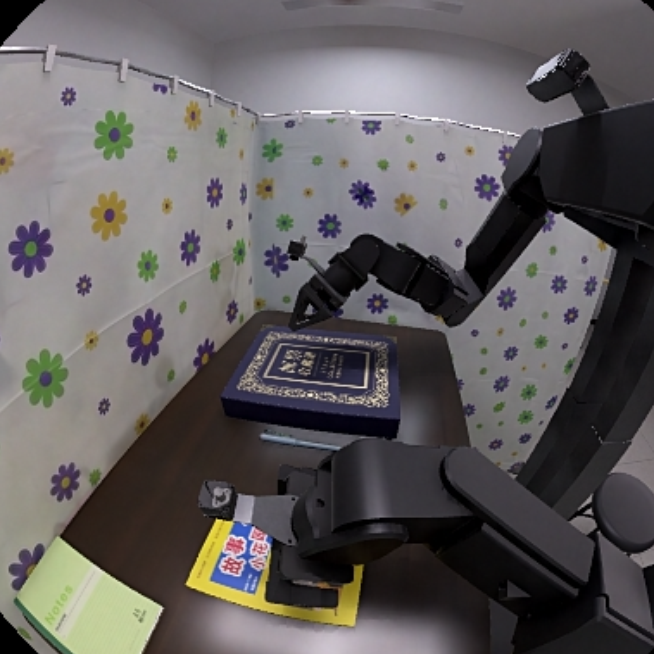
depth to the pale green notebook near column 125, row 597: 8.4 inches
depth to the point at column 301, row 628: 8.9 inches
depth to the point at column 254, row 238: 35.5 inches
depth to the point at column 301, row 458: 18.6 inches
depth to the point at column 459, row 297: 22.4 inches
